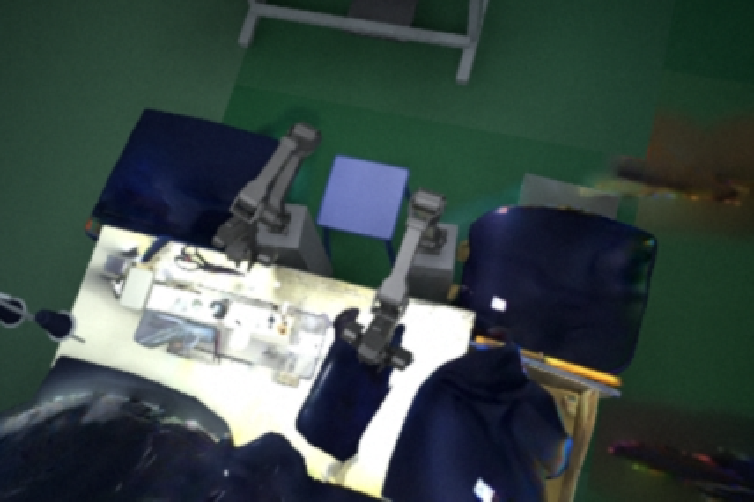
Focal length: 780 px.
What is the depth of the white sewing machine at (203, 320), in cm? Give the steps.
True size: about 53.8 cm
Edge pixels: (118, 301), (304, 344)
Size in pixels = sqrt((304 - 118)^2 + (344 - 301)^2) = 191 px
Depth = focal length * true size / size in pixels = 780 * 53.8 / 191 = 219.7 cm
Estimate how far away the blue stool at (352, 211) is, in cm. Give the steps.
True size: about 26.9 cm
Edge pixels: (320, 205), (398, 220)
Size in pixels = sqrt((398 - 320)^2 + (220 - 205)^2) = 79 px
Depth = focal length * true size / size in pixels = 780 * 26.9 / 79 = 265.6 cm
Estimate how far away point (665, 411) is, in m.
2.708
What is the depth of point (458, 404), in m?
2.115
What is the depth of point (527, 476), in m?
2.021
